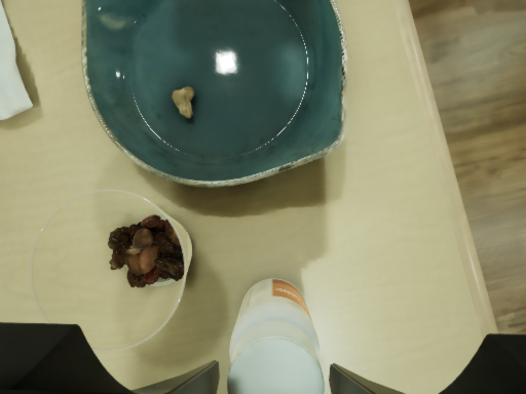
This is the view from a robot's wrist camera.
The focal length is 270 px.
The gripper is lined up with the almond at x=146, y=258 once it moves 9.3 cm to the left and 2.1 cm up.
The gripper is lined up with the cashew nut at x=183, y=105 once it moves 6.7 cm to the left and 12.7 cm up.
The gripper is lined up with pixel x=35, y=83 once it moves 20.2 cm to the left and 14.4 cm up.
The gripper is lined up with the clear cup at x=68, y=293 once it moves 12.6 cm to the left and 1.8 cm up.
